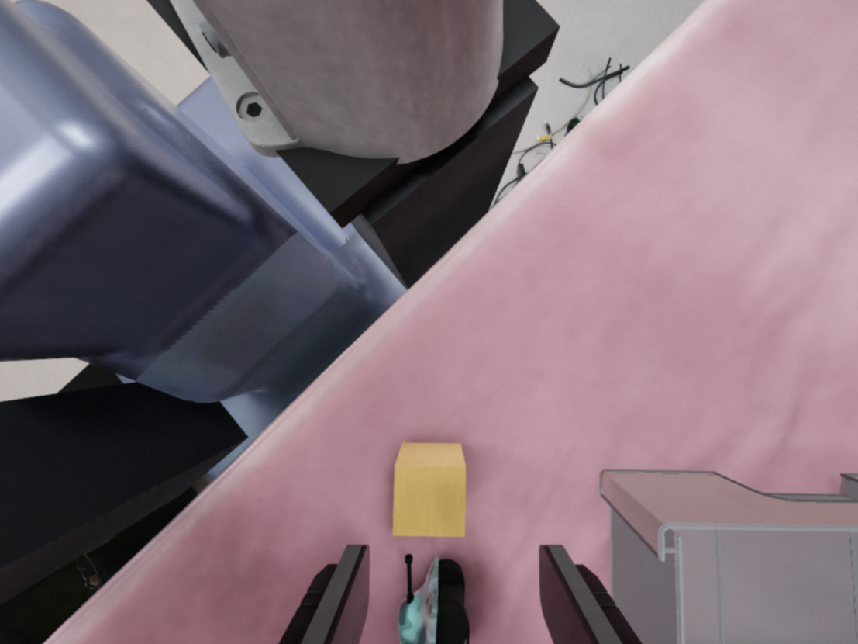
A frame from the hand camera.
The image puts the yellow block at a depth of 149 millimetres.
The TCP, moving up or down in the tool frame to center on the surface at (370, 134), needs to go 180 millimetres up.
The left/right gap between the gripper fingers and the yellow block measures 13 millimetres to the left.
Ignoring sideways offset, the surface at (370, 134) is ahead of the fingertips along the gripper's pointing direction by 47 millimetres.
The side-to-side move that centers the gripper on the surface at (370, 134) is 40 millimetres to the left.
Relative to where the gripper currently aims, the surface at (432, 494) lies 8 millimetres to the left and 3 millimetres up.
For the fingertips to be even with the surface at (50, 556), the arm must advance 195 millimetres.
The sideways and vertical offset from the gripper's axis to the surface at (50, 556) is 364 millimetres to the left and 124 millimetres down.
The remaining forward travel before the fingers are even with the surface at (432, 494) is 49 millimetres.
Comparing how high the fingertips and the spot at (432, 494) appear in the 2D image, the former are lower.
